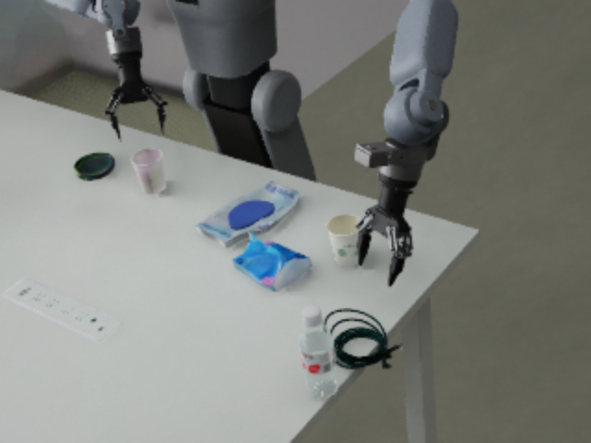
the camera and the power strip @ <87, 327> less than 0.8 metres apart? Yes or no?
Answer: No
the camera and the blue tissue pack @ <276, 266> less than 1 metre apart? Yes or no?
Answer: No
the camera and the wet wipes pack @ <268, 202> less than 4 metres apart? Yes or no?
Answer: Yes
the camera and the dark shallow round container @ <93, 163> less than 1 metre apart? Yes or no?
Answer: No
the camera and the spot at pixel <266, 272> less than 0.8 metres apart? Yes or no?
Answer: No
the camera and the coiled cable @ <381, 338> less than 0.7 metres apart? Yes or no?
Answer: No
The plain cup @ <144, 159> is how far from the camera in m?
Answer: 2.21
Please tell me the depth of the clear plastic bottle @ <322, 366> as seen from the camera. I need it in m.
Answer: 1.56
